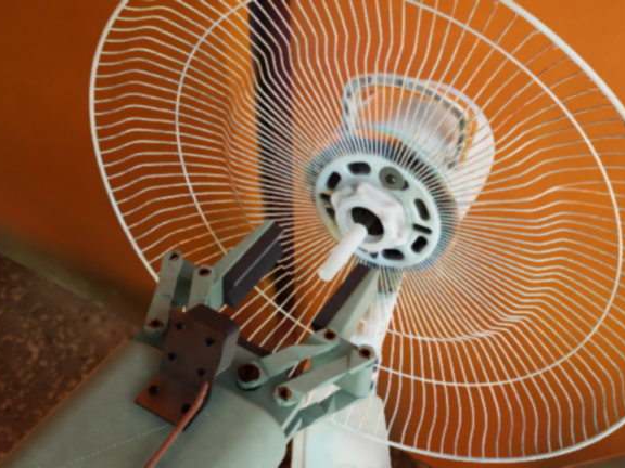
Prompt: Report the depth value at the white ring nut at pixel column 368, row 199. In centimeters, please. Tell me briefly.
Response: Maybe 52.4 centimeters.

Prompt: Of pixel column 126, row 405 and the small white cylinder at pixel column 356, row 231, which is a longer way from the camera? Answer in a sentence.
Response: The small white cylinder at pixel column 356, row 231 is the farther one.

Prompt: Relative to the camera, is pixel column 349, row 277 nearer than pixel column 346, row 431? True or false?
Response: true

Prompt: How far is pixel column 347, row 447 beyond pixel column 340, row 353 as seen from the camera (centimeters)? Answer in a sentence.
Response: Pixel column 347, row 447 sits 25.5 centimeters further back.

Prompt: From where the camera stands, is pixel column 196, row 293 or pixel column 327, row 203 closer? Answer in a sentence.
Response: That would be pixel column 196, row 293.

Prompt: The white ring nut at pixel column 368, row 199 is how far from the small white cylinder at pixel column 356, row 231 (centimeters)? Answer in a sentence.
Response: My estimate is 2.0 centimeters.

